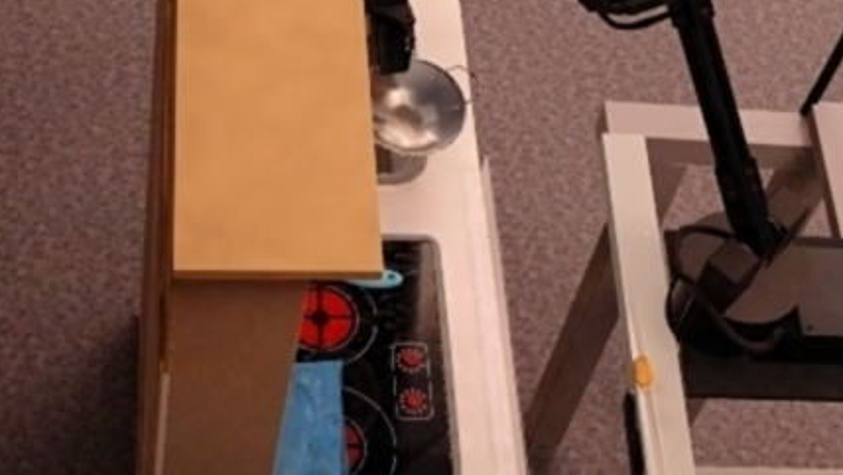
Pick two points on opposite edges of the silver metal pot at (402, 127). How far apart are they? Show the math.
True span ≈ 8.8 cm
Edge pixels: (424, 59), (424, 155)
Span in the image = 155 - 59 = 96 px
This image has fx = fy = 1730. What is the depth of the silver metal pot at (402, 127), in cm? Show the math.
Distance = focal length × true span / span in the image = 1730 × 8.8 / 96 = 158.6 cm
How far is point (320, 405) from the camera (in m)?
1.352
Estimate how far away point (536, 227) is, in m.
2.307
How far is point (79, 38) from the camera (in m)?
2.357
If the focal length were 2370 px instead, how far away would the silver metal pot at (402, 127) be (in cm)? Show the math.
Distance = focal length × true span / span in the image = 2370 × 8.8 / 96 = 217.2 cm
